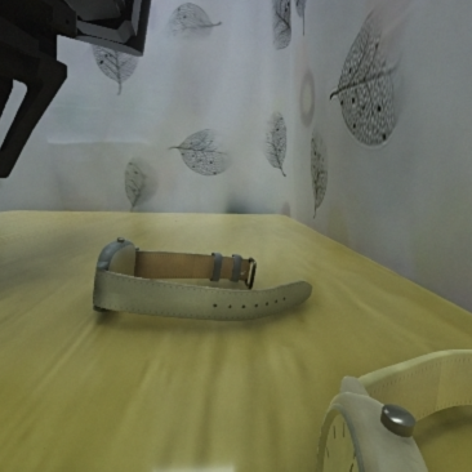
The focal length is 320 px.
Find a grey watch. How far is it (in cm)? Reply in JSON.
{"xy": [137, 274], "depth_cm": 17.4}
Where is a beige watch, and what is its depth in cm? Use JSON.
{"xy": [415, 391], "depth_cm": 7.2}
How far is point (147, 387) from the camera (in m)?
0.097
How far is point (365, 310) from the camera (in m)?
0.158
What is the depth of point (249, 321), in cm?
14.4
